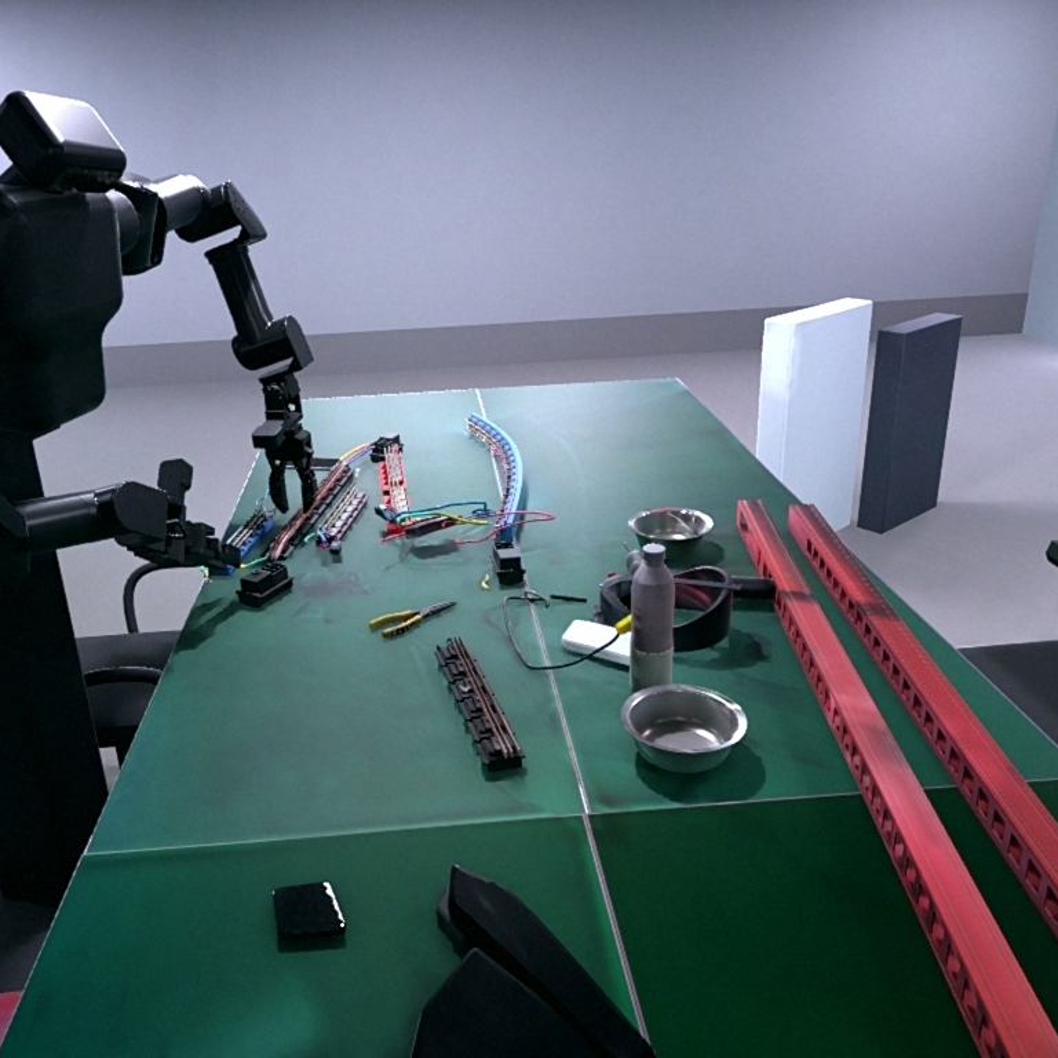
Estimate the distance between the camera and the grey bottle @ x=645, y=598. In m, please. No need to be exact. Return JSON.
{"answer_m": 1.4}
Can you tell whether the steel bowl @ x=663, y=729 is broader than 0.4 meters? Return JSON.
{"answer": false}
Which sits in front relative to the camera, the steel bowl @ x=663, y=729 or the flat black block @ x=324, y=916? Return JSON.
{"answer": "flat black block"}
Before the grasp: does the flat black block @ x=324, y=916 fit within a 0.1 meters grip aperture? Return JSON.
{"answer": true}
